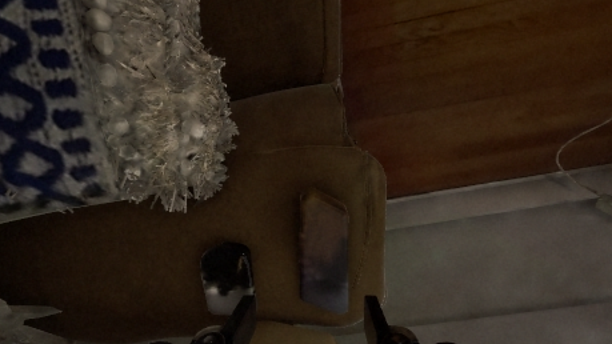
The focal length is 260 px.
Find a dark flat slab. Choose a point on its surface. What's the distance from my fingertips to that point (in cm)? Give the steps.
Where the fingertips would meet: pixel (310, 306), depth ~ 16.1 cm
Dark flat slab: pixel (316, 231), depth ~ 22.4 cm
Forward = object depth - fingertip depth = 22.4 - 16.1 = 6.3 cm
Right of the fingertips ~ 0.2 cm
Down from the fingertips ~ -3.8 cm
Total distance = sqrt(forward**2 + right**2 + down**2) = sqrt(6.3**2 + 0.2**2 + (-3.8)**2) = 7.4 cm
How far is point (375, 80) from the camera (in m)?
0.84
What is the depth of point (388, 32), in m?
0.78
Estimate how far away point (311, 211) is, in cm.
21.5
